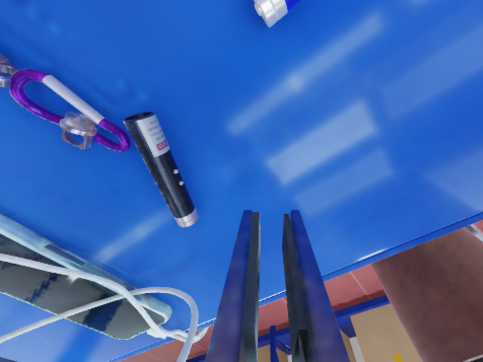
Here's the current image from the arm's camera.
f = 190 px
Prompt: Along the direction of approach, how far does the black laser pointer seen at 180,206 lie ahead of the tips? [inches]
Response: Still 0.8 inches.

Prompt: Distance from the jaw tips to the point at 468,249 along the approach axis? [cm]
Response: The point at 468,249: 12.6 centimeters.

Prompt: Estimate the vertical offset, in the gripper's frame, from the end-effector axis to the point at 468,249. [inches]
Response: The gripper's vertical error to the point at 468,249, expressed in its own frame, is 6.3 inches down.

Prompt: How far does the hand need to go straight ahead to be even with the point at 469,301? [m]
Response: 0.064 meters or so.

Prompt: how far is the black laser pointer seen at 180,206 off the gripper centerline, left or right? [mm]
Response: For the black laser pointer seen at 180,206: 49 millimeters left.

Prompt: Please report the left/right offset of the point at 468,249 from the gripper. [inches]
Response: Estimate: 11.2 inches right.

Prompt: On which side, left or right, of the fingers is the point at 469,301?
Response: I'm going with right.

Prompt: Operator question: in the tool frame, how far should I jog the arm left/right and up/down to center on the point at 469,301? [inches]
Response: The in-plane displacement from the gripper axis to the point at 469,301 amounts to 9.4 inches right and 7.0 inches down.

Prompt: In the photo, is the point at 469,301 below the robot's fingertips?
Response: Yes.

